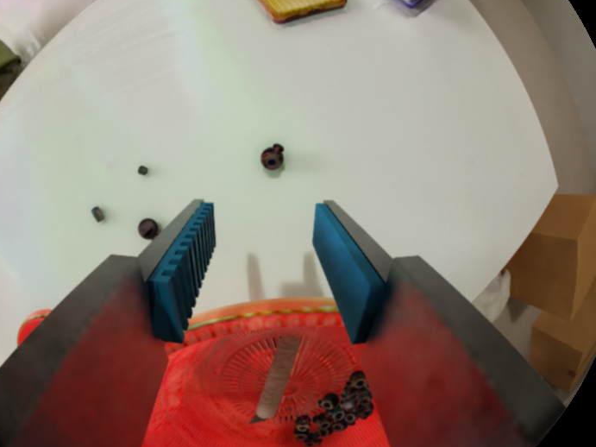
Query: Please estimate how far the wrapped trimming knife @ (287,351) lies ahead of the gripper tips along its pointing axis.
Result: ~1.7 inches
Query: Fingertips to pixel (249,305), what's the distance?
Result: ~1.7 inches
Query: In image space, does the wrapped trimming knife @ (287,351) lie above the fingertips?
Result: No
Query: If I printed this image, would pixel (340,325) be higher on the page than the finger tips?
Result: No
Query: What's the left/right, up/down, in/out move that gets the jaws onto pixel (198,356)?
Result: Left 2.1 inches / down 5.6 inches / forward 2.0 inches
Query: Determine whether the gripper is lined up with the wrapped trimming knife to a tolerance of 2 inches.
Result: No
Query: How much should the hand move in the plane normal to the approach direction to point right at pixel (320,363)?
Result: Right 1.9 inches / down 6.1 inches
